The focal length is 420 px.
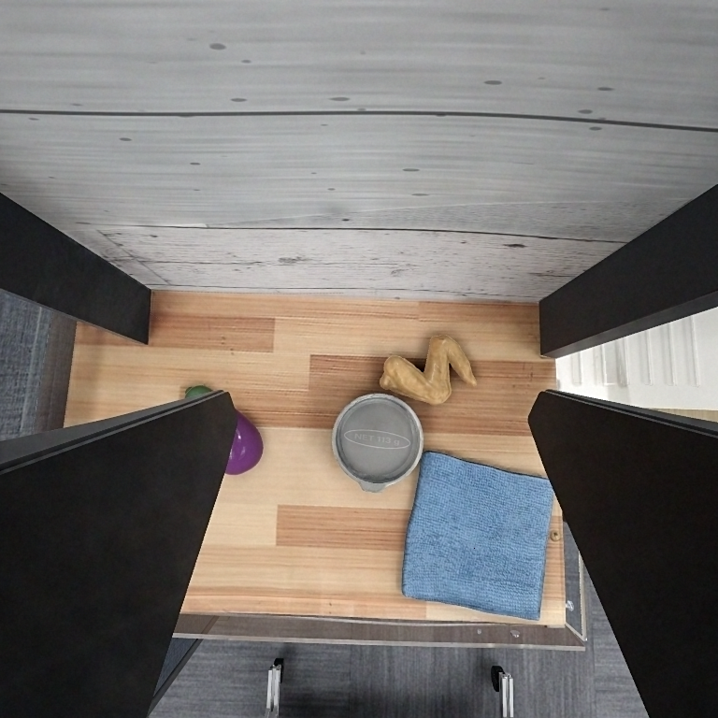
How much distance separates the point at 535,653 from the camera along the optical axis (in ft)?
2.82

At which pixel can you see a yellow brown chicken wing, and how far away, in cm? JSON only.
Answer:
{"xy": [428, 381], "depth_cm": 32.2}

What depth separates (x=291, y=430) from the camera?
1.098 feet

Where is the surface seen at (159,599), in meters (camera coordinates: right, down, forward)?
(-0.033, 0.040, 0.068)

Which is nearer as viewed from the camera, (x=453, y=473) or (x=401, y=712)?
(x=453, y=473)

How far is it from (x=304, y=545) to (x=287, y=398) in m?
0.11

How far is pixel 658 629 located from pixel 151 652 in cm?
7.9

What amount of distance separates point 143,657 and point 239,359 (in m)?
0.29

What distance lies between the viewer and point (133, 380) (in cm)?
34.1

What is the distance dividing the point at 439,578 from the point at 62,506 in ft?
1.04

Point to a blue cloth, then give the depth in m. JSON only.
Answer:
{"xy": [477, 553], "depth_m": 0.313}

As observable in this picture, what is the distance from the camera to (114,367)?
0.34 metres

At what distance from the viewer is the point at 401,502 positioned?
0.33 meters

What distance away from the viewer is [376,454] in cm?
30.8

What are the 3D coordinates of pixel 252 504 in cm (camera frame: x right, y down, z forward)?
(-8.3, 11.4, 32.6)

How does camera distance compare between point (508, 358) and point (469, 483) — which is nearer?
point (469, 483)

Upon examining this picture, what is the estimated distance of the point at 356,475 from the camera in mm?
304

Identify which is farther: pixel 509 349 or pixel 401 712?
pixel 401 712

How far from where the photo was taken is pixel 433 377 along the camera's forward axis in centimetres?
32.3
